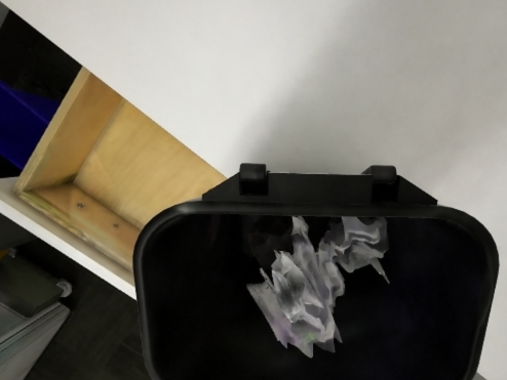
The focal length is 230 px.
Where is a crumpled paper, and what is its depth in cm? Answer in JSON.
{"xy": [287, 312], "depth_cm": 15.2}
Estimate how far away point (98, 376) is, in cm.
135.8
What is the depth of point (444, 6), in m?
0.240
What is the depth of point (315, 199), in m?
0.114
